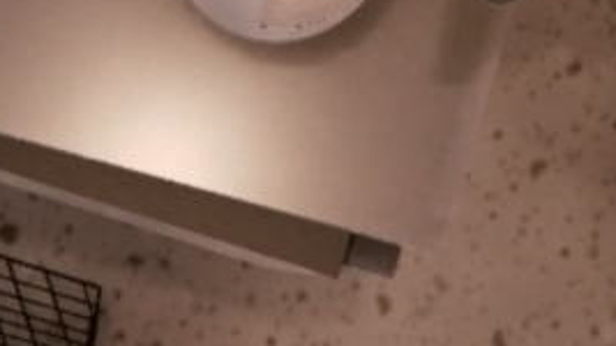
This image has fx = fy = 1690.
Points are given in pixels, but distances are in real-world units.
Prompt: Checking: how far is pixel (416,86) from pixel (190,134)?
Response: approx. 7.3 cm

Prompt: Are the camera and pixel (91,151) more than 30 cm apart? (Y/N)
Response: Y

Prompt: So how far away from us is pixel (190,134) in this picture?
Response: approx. 53.3 cm

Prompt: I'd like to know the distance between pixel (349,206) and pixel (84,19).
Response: approx. 10.3 cm

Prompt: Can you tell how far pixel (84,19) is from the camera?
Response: approx. 53.3 cm

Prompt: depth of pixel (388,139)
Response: approx. 53.7 cm

